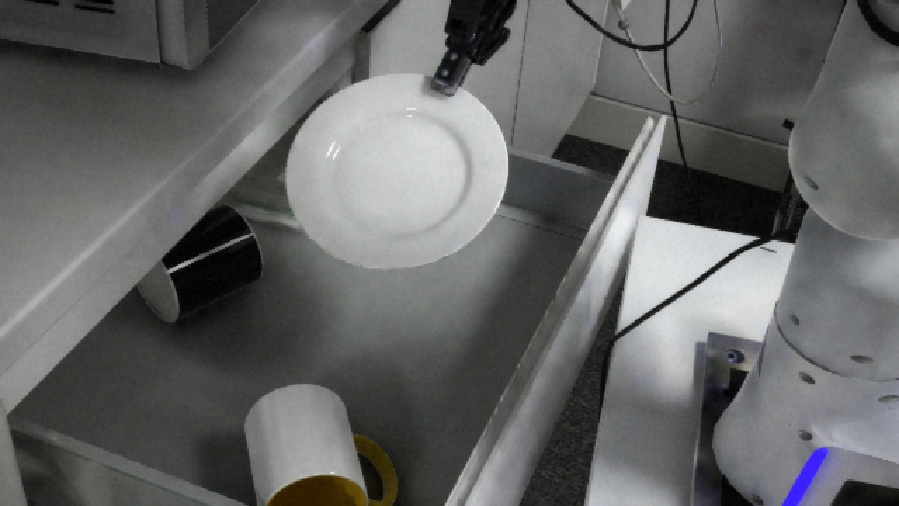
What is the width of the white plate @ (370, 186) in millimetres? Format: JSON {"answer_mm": 188}
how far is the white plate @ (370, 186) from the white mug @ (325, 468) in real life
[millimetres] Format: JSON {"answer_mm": 256}
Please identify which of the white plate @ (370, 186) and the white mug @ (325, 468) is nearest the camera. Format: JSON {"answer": "white mug"}
